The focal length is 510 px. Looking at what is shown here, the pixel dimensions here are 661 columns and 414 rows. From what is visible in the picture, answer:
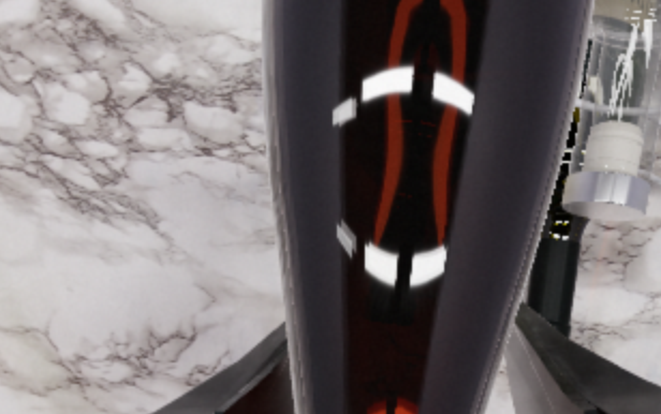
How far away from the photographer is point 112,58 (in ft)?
1.339

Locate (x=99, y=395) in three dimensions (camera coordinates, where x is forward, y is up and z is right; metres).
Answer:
(0.360, -0.135, -0.145)

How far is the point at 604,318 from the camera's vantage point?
306mm

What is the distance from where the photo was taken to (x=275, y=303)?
1.153 ft

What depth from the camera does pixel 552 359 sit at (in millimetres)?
89

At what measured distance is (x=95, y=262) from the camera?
0.380m

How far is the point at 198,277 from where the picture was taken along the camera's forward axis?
365 millimetres

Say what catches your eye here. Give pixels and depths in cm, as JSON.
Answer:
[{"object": "dark wine bottle", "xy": [406, 222], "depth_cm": 9.3}]

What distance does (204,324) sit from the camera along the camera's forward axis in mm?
357

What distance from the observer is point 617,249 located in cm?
31.5
